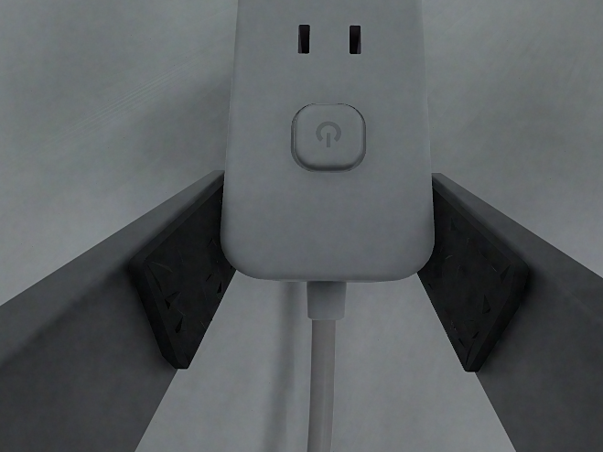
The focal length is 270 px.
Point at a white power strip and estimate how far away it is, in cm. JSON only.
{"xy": [298, 142], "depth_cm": 6.0}
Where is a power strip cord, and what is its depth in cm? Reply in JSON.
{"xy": [323, 349], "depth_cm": 7.1}
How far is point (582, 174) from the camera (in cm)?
12.7
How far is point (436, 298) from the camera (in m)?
0.06
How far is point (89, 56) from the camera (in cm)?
13.5
